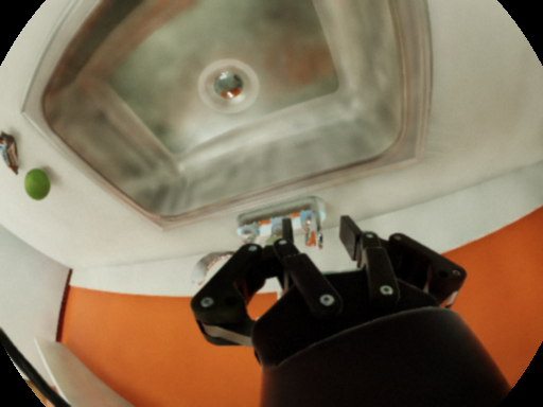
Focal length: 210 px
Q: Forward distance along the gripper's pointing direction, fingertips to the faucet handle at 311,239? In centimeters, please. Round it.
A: 9 cm ahead.
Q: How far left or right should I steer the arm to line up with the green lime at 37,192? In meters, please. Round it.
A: It's 0.44 m to the left.
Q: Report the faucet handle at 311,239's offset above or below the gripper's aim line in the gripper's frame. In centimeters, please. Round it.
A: Move 6 cm down.
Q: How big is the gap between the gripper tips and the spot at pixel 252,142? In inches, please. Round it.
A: About 9 in.
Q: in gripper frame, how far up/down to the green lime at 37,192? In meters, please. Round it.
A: Shift 0.03 m up.
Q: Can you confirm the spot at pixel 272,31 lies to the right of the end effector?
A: no
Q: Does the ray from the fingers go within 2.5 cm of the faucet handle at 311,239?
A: no
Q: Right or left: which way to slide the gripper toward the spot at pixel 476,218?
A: Right, no doubt.
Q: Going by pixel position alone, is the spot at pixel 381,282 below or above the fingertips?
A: The spot at pixel 381,282 appears below the fingertips in the photo.
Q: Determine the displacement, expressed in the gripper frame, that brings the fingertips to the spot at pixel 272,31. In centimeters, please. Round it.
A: It's 4 cm to the left, 22 cm up and 11 cm forward in the gripper's frame.
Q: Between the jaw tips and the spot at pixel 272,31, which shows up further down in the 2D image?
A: In the 2D image, the jaw tips appear further down.
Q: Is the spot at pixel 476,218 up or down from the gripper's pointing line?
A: In the gripper frame, pointing straight at the spot at pixel 476,218 requires the gripper to move down.
